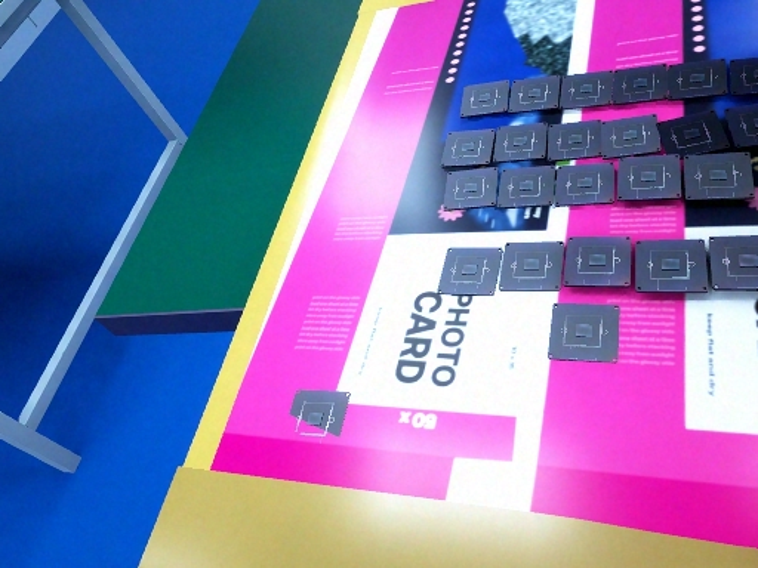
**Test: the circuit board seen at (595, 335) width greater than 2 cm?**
Yep

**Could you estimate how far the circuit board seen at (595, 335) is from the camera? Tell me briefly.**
It's 36.1 cm away.

